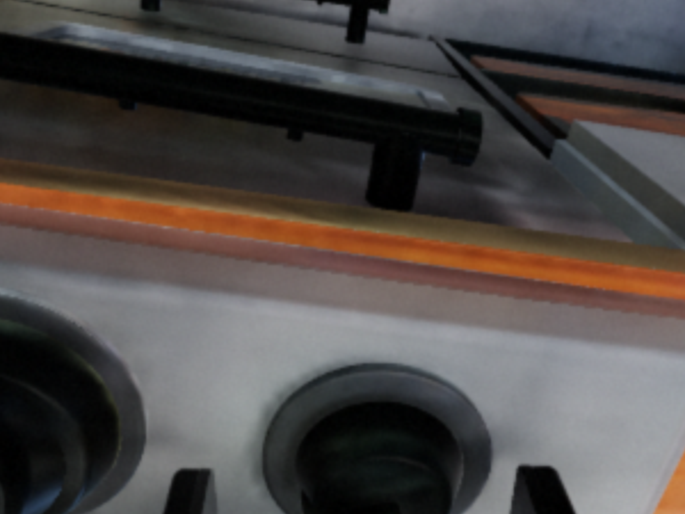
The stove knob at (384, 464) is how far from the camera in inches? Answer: 4.9
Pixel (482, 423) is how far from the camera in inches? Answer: 5.3
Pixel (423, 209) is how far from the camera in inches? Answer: 7.8
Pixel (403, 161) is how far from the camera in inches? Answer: 7.2
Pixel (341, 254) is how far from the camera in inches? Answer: 5.2
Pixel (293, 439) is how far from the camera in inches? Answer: 5.3
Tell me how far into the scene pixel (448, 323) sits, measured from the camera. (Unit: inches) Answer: 5.0
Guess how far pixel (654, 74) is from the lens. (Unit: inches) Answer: 25.3
